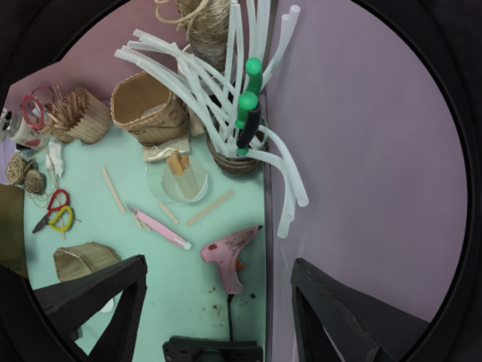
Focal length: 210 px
Seen from the hand camera, aiming at the popsicle stick holder at (96, 119) calls for a shift up.
Along the tool axis, the pink hot glue gun at (230, 246) sits beyond the tool tip by 23 cm.
To reach the popsicle stick at (117, 198), the hand has to go left.
I need to move sideways to line up with the spot at pixel (160, 305), and the move is 16 cm left.
In the tool frame, the spot at pixel (243, 341) is offset from the fingertips by 2 cm right, 35 cm down and 14 cm forward.
